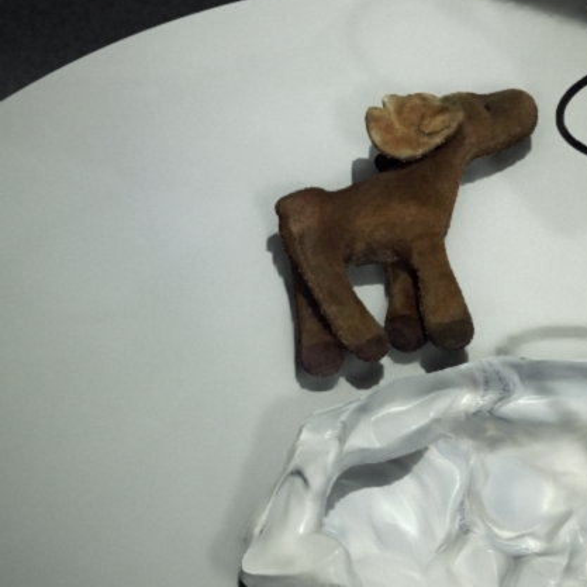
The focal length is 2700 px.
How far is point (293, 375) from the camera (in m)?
1.73
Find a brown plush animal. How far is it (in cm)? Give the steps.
Location: (384, 225)
Edge pixels: (395, 94), (438, 347)
Size in pixels = sqrt((438 - 395)^2 + (347 - 94)^2) = 257 px
Real size: about 16.9 cm
Depth = focal length * real size / size in pixels = 2700 * 16.9 / 257 = 177.5 cm
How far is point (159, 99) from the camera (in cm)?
181.6
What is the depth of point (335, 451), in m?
1.62
